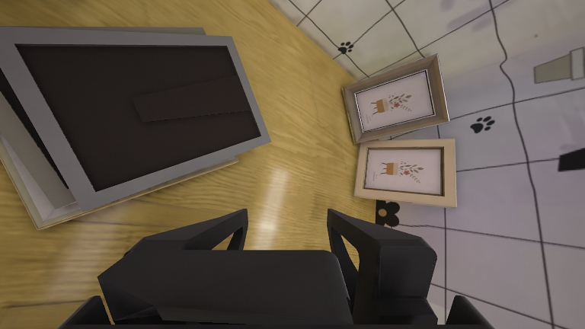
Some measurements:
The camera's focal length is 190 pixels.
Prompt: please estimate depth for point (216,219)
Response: 10 cm

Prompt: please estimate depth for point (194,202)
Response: 26 cm

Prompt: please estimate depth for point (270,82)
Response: 35 cm

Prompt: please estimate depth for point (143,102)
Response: 19 cm

